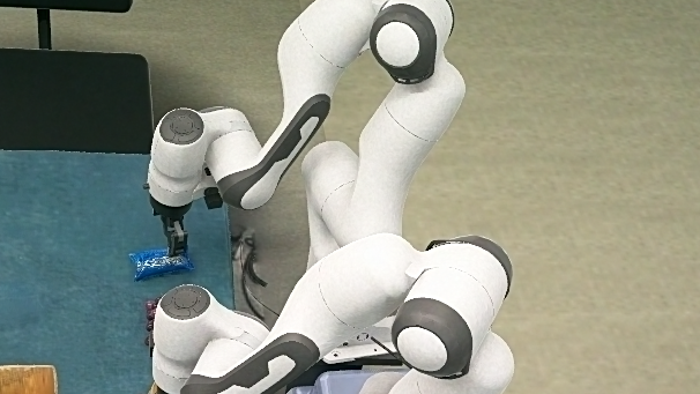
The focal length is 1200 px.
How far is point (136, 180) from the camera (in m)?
2.47
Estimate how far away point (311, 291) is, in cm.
157.4
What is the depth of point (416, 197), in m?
3.69
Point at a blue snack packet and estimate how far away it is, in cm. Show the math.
Position in the image: (141, 260)
Edges: (137, 266), (188, 257)
Apparent span = √((188 - 137)² + (266 - 257)²) = 52 px
True span ≈ 10.3 cm
Distance from the camera = focal length · true span / apparent span = 1200 · 10.3 / 52 = 237.7 cm
